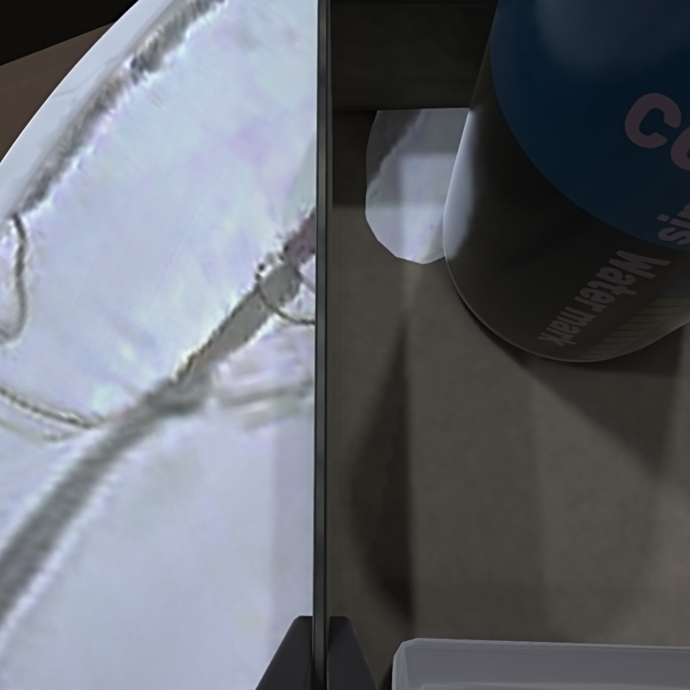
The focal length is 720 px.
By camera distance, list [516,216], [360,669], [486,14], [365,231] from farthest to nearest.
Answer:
[365,231]
[486,14]
[516,216]
[360,669]

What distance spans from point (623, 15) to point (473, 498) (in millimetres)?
114

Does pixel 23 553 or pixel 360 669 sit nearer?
pixel 360 669

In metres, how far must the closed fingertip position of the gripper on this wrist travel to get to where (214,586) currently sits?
0.051

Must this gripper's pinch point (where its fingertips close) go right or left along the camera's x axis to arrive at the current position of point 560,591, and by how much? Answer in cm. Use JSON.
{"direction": "right", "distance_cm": 5.2}

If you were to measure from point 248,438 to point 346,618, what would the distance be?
0.213 feet

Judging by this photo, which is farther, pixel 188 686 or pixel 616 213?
pixel 188 686

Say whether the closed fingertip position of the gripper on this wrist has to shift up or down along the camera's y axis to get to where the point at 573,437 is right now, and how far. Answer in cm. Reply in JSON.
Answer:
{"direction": "up", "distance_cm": 2.9}

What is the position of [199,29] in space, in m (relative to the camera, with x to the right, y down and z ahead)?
(-0.041, -0.088, 0.203)

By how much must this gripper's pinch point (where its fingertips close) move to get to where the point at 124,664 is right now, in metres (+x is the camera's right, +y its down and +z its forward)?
(-0.045, 0.020, 0.038)

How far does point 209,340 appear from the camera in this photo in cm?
18.1

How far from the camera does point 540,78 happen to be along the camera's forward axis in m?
0.096

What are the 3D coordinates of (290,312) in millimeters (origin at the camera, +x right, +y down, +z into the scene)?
(-14, -8, 181)

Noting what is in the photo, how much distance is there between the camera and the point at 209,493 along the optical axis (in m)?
0.170

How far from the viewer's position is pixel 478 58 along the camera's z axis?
0.569 feet

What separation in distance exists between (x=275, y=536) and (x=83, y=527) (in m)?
0.045

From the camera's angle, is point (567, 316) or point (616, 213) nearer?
point (616, 213)

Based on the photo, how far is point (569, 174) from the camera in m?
0.103

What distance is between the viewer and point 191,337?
0.182 m

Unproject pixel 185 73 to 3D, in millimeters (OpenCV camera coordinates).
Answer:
(-44, -75, 198)

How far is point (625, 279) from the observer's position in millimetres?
119

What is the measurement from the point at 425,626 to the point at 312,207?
0.105 m

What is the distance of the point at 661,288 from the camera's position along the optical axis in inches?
4.68

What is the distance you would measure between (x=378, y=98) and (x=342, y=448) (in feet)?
0.300

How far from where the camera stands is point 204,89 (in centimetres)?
19.6

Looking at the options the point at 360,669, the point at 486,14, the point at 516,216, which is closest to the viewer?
the point at 360,669

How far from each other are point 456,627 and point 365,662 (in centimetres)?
6.2
